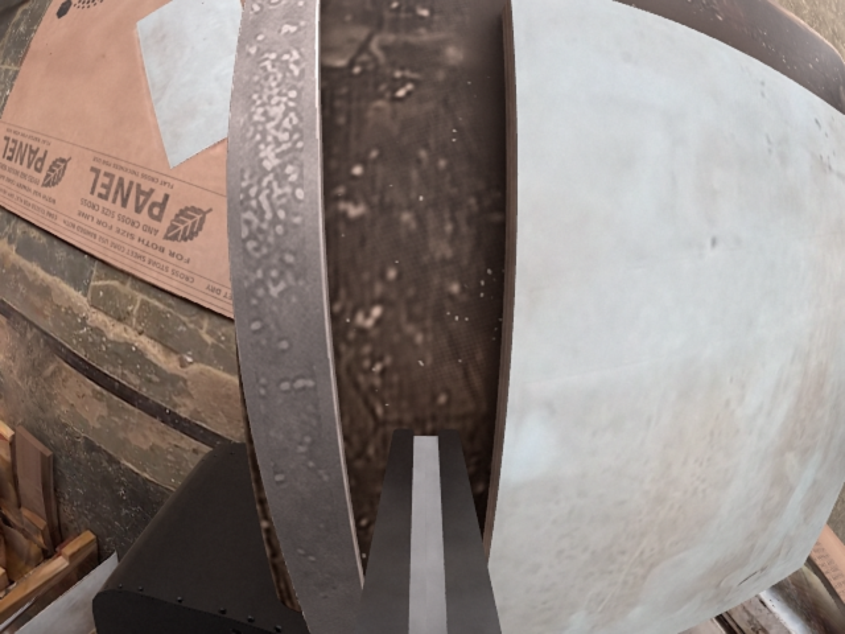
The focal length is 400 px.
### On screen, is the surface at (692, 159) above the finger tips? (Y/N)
Y

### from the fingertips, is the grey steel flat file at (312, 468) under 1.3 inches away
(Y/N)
N

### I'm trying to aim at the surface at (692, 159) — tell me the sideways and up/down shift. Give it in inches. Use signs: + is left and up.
(-3.0, +2.8)

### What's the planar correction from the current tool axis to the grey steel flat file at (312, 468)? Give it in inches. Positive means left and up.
(+1.3, -0.9)

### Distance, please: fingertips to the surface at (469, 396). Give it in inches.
1.4

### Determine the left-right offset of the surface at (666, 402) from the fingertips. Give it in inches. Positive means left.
-2.9

